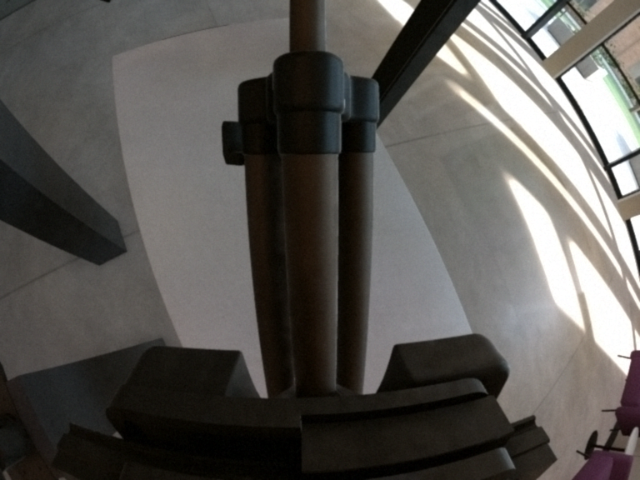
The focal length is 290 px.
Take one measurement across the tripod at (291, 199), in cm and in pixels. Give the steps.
Physical size ≈ 5.7 cm
Endpoints: (246, 199), (373, 199)
Size in the image = 373 - 246 = 127 px
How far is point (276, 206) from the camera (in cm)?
12.8
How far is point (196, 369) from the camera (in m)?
0.041
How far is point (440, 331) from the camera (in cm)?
43.5
